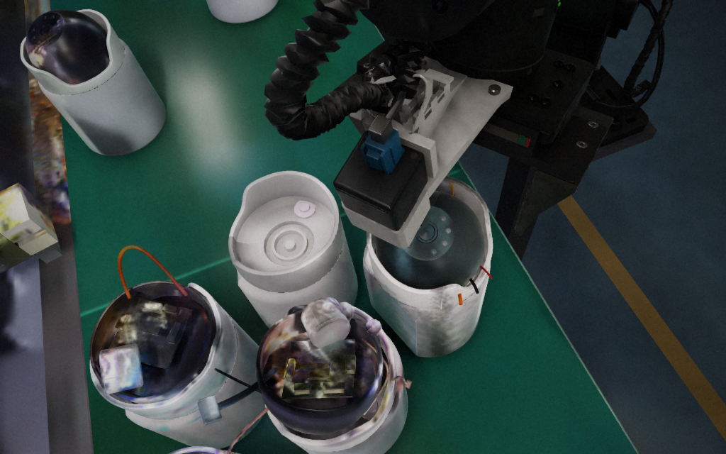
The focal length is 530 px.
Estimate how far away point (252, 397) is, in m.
0.383
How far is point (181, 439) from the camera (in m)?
0.365
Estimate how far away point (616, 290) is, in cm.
121.5
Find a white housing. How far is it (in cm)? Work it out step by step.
Pixel: (118, 105)
Opposite edges: (58, 110), (135, 57)
Size in pixels = √((135 − 58)² + (110 − 57)²) = 93 px
Real size ≈ 9.0 cm
Depth = focal length × real size ÷ size in pixels = 530 × 9.0 ÷ 93 = 51.3 cm
